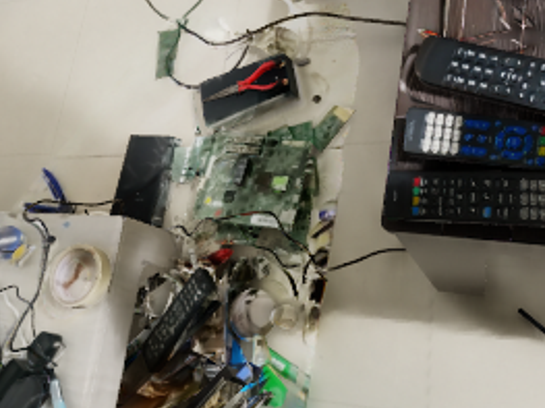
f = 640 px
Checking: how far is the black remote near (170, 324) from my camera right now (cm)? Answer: 99.2
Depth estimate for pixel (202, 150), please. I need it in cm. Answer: 111.7
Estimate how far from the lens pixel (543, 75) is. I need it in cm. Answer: 54.7
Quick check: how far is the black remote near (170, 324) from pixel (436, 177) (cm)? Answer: 56.1
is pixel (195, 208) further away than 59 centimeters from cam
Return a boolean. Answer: True
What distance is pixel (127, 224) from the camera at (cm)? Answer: 96.8
